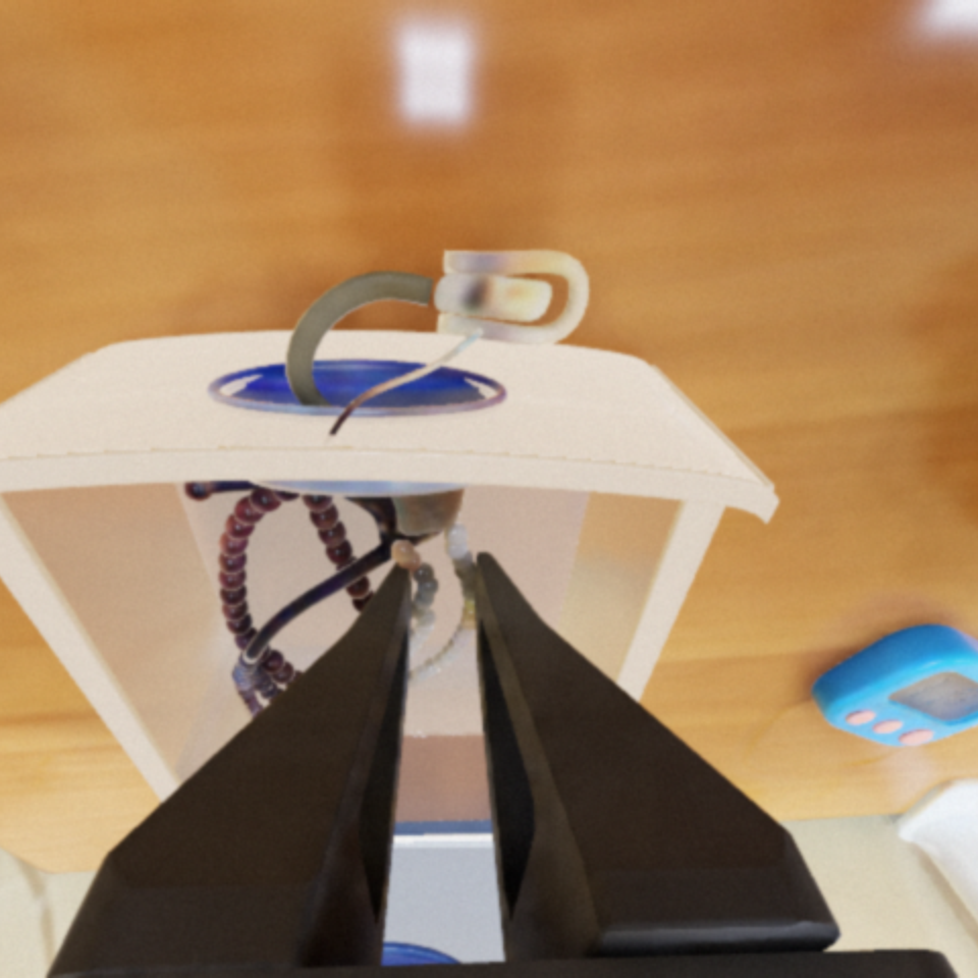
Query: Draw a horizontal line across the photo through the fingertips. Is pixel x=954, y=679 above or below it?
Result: below
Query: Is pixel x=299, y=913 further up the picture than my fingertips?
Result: no
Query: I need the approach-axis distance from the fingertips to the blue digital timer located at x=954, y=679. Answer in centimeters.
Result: 2.4
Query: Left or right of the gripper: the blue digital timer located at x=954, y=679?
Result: right
